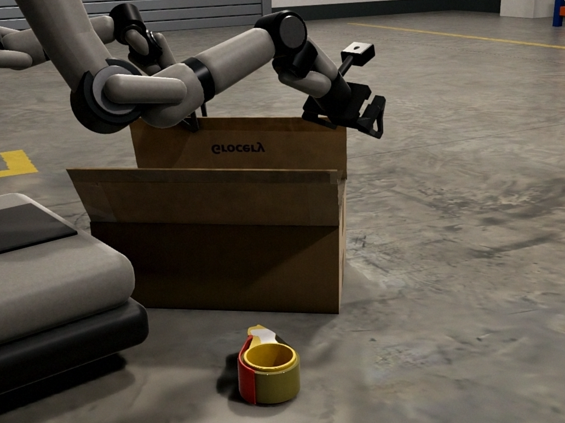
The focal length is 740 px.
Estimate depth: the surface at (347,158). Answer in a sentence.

The surface at (347,158) sits about 237.4 centimetres away.

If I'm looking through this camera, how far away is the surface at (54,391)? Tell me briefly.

111.1 centimetres from the camera.

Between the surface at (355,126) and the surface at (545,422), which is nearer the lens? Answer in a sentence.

That would be the surface at (545,422).

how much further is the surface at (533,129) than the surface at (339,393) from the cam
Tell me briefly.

by 159.1 centimetres

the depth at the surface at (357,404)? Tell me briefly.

Close to 106.2 centimetres.

